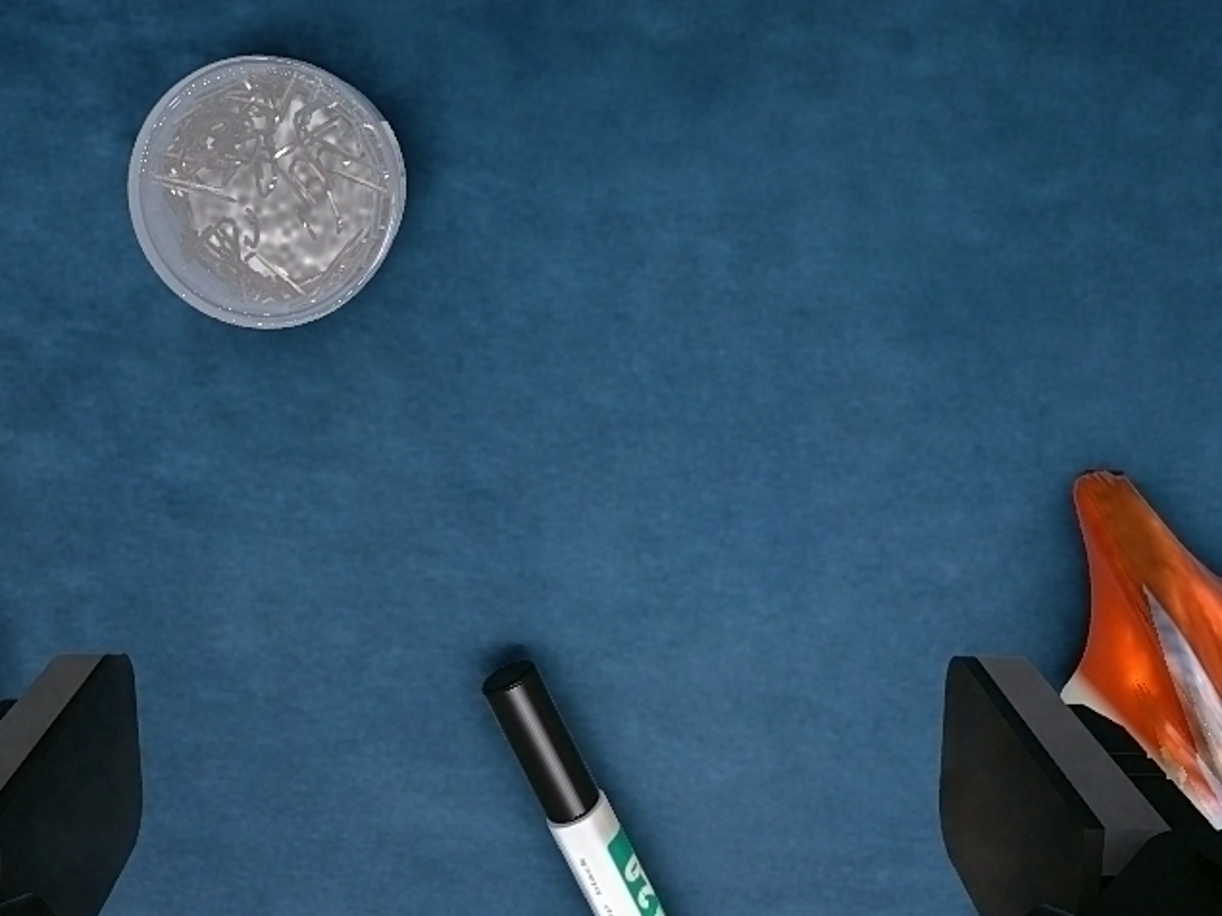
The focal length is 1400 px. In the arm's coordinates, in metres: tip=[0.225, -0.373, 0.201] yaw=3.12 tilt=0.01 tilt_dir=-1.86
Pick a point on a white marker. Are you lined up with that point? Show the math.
White marker: pixel (636, 909)
Going straight down, the gripper lands at: (538, 376)
Error right in the picture ≈ 0.024 m
Error up in the picture ≈ -0.133 m
Picture right, in the arm's axes = (cos(yaw), sin(yaw)) = (cos(3.12), sin(3.12)) = (-1.000, 0.022)
Picture up, in the arm's axes = (-sin(yaw), cos(yaw)) = (-0.022, -1.000)
Move = error right * picture right + error up * picture up = 0.024 * (-1.000, 0.022) + (-0.133) * (-0.022, -1.000) = (-0.021, 0.134) m
Goal = tip + move = (0.225, -0.373) + (-0.021, 0.134) = (0.204, -0.239) m
Distance to move = sqrt((-0.021)^2 + 0.134^2) = 0.136 m
Lined up (within 0.02 m)? 0.136 >= 0.02, so no
